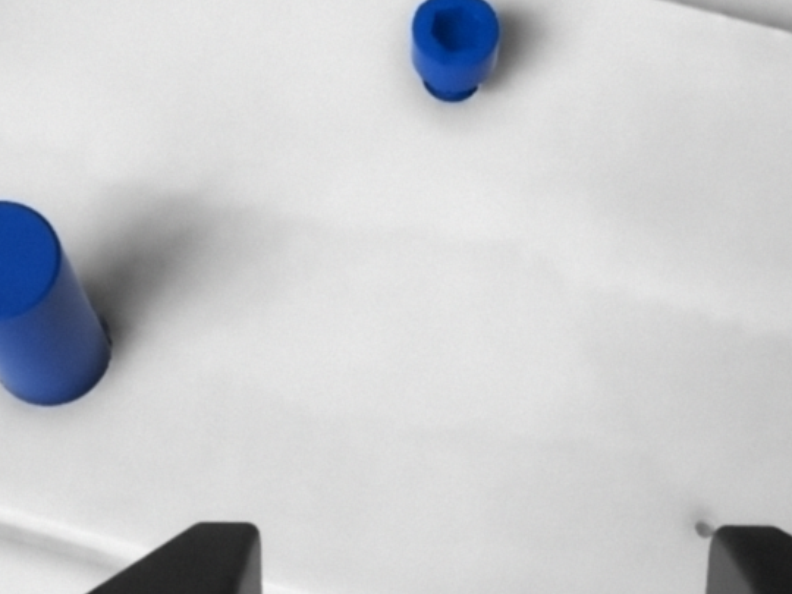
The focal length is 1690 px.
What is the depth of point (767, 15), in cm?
28.0
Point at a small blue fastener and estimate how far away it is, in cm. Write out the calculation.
Pixel: (448, 66)
Edges: (411, 46), (498, 46)
Span in pixels = 498 − 411 = 87 px
Real span ≈ 1.3 cm
Distance from the camera = focal length × real span ÷ span in pixels = 1690 × 1.3 ÷ 87 = 25.3 cm
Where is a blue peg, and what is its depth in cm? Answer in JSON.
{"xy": [34, 302], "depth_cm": 20.6}
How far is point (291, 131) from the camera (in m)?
0.255
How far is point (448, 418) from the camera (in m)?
0.240
